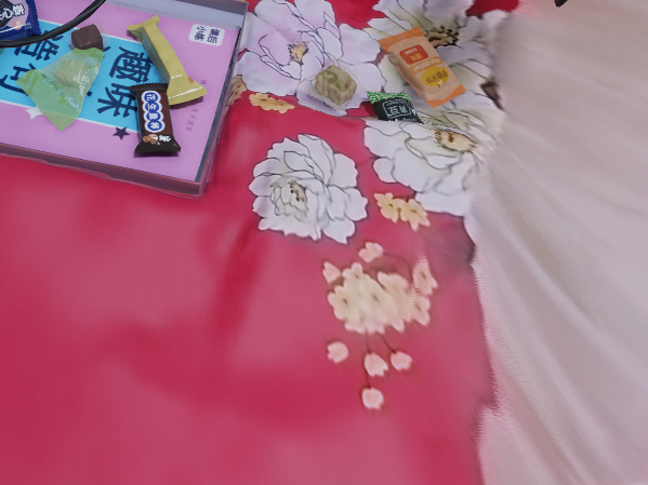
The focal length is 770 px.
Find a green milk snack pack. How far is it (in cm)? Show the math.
Position in the image: (58, 79)
Edges: (37, 107), (100, 50)
Size in pixels = √((100 - 37)² + (107 - 50)²) = 85 px
True size ≈ 8.1 cm
Distance from the camera = focal length · true size / size in pixels = 770 · 8.1 / 85 = 73.4 cm
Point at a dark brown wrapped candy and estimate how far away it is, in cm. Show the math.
Position in the image: (76, 39)
Edges: (68, 36), (109, 36)
Size in pixels = 109 - 68 = 41 px
True size ≈ 4.0 cm
Distance from the camera = focal length · true size / size in pixels = 770 · 4.0 / 41 = 75.1 cm
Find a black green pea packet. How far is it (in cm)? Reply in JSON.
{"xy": [383, 106], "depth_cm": 76.5}
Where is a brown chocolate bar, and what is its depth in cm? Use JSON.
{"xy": [150, 126], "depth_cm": 71.6}
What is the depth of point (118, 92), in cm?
75.4
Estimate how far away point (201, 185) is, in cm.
70.9
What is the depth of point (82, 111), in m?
0.736
